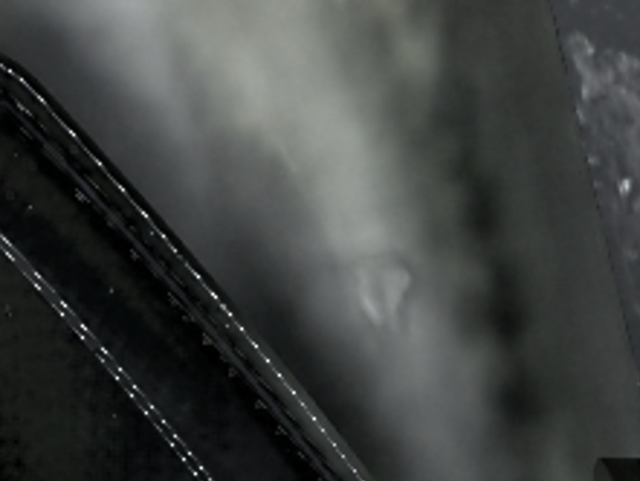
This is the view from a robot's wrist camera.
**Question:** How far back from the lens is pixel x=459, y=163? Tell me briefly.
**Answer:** Somewhere near 17.4 inches.

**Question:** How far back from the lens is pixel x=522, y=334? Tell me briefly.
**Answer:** Somewhere near 17.9 inches.

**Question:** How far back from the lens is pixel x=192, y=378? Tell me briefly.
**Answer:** Somewhere near 18.2 inches.

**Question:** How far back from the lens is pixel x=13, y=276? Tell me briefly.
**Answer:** Somewhere near 17.8 inches.

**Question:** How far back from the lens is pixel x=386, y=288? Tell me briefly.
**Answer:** Somewhere near 18.0 inches.

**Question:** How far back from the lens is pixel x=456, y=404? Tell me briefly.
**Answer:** Somewhere near 18.4 inches.

